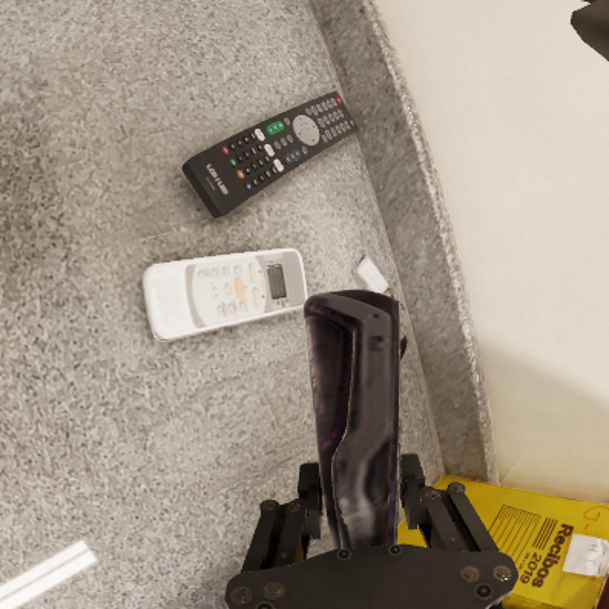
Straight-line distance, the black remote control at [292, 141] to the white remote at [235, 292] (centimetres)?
14.4 centimetres

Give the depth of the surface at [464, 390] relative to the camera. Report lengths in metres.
0.427 metres

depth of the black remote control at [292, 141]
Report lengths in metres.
0.332 metres

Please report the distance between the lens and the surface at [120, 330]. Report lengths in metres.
0.255 metres

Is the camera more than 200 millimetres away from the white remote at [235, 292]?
Yes

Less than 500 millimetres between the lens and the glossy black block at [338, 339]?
Yes

